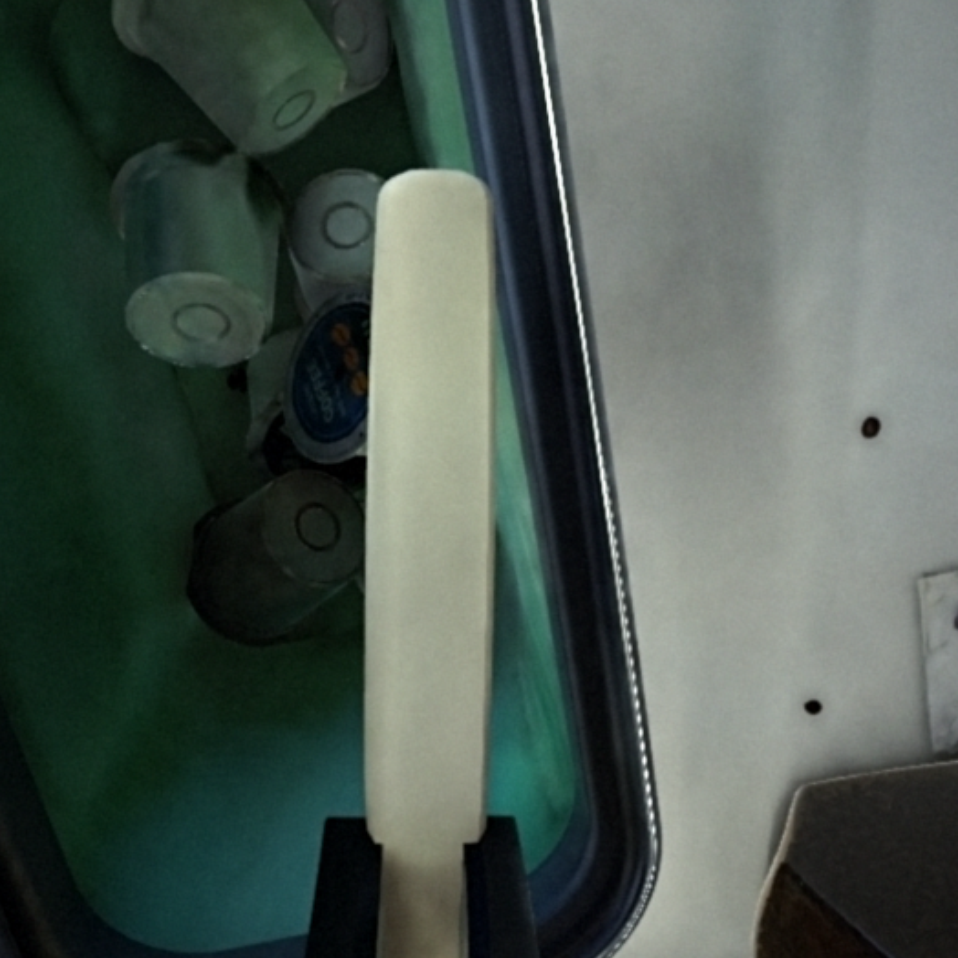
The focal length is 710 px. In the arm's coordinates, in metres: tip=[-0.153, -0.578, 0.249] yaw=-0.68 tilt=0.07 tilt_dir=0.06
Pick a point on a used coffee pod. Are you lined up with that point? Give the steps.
Used coffee pod: pixel (172, 192)
Spot straight below the gripper: (397, 488)
Error right in the image ≈ -0.059 m
Error up in the image ≈ 0.090 m
Image right, in the arm's axes = (cos(yaw), sin(yaw)) = (cos(-0.68), sin(-0.68)) = (0.778, -0.629)
Image up, in the arm's axes = (-sin(yaw), cos(yaw)) = (0.629, 0.778)
Move = error right × image right + error up × image up = -0.059 × (0.778, -0.629) + 0.090 × (0.629, 0.778) = (0.011, 0.107) m
Goal = tip + move = (-0.153, -0.578) + (0.011, 0.107) = (-0.142, -0.471) m
Length of the move = √(0.011² + 0.107²) = 0.108 m
Lined up (within 0.02 m)? 0.108 ≥ 0.02, so no
